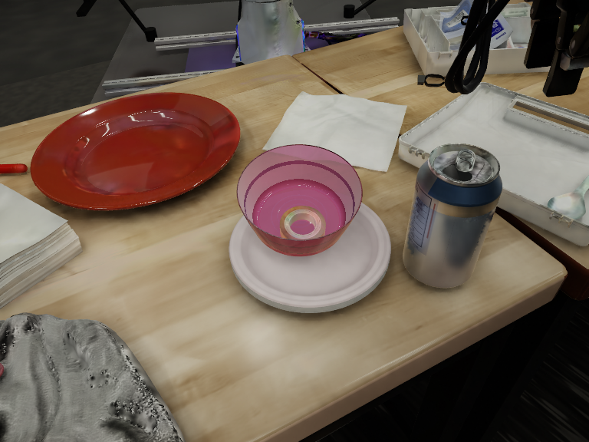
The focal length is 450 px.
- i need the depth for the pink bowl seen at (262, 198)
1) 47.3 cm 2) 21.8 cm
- 1
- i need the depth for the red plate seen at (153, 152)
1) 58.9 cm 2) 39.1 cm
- 1
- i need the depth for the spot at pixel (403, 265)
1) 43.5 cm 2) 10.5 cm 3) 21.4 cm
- 1
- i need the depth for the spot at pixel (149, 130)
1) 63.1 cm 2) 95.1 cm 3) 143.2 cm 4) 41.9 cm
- 1
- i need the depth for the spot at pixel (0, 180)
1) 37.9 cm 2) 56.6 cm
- 2
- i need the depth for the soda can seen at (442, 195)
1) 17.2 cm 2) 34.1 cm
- 2
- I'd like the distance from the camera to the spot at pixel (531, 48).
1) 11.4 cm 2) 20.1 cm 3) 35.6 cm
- 3
